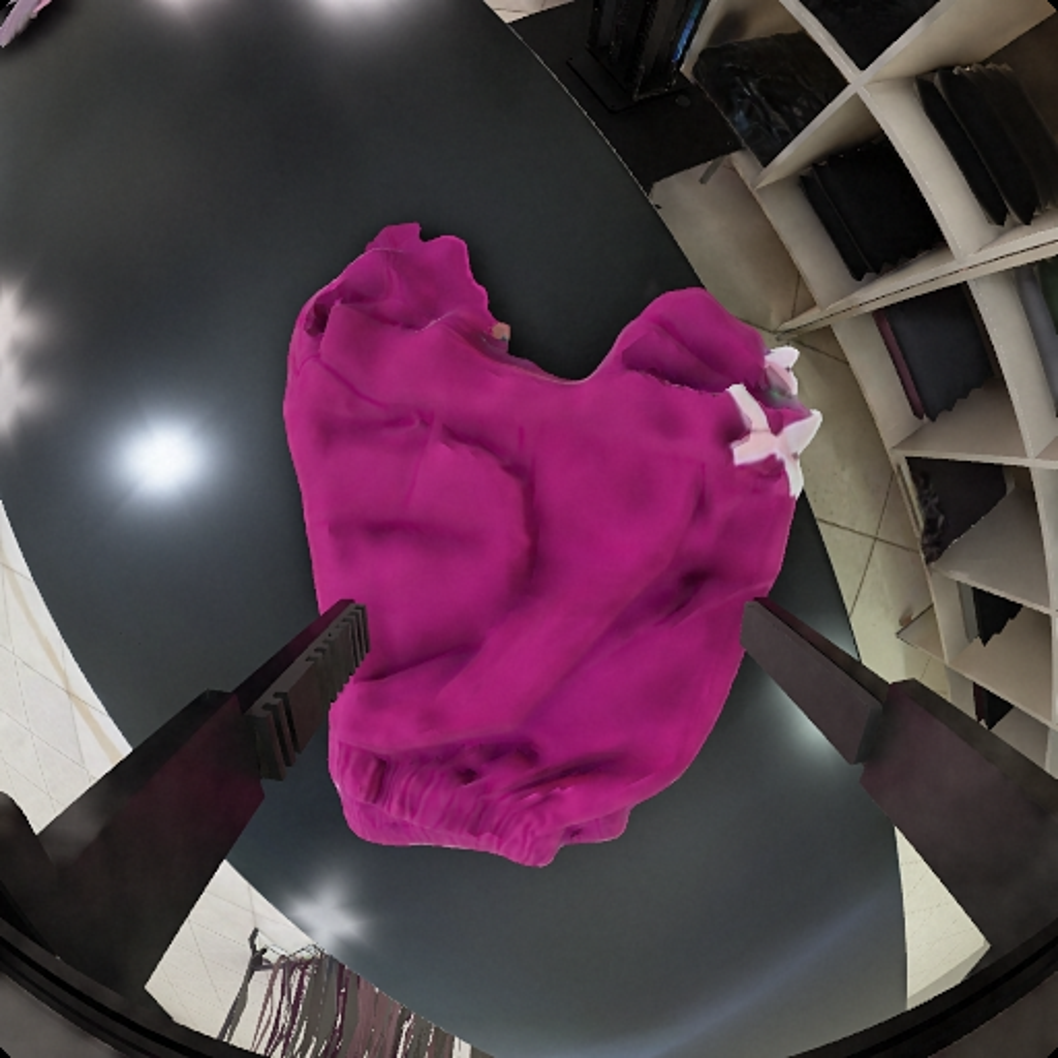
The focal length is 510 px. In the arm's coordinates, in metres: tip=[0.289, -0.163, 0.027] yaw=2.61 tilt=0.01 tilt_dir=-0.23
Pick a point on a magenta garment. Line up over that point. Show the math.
Magenta garment: pixel (484, 693)
Going straight down, the gripper lands at: (552, 582)
Gap right in the image ≈ -0.020 m
Gap up in the image ≈ -0.028 m
Image right, in the arm's axes = (cos(yaw), sin(yaw)) = (cos(2.61), sin(2.61)) = (-0.862, 0.507)
Image up, in the arm's axes = (-sin(yaw), cos(yaw)) = (-0.507, -0.862)
Move = gap right * image right + gap up * image up = -0.020 * (-0.862, 0.507) + (-0.028) * (-0.507, -0.862) = (0.031, 0.014) m
New position = tip + move = (0.289, -0.163) + (0.031, 0.014) = (0.320, -0.149) m
Length of the move = sqrt(0.031^2 + 0.014^2) = 0.034 m
Lined up before moving (within 0.02 m)? 0.034 >= 0.02, so no
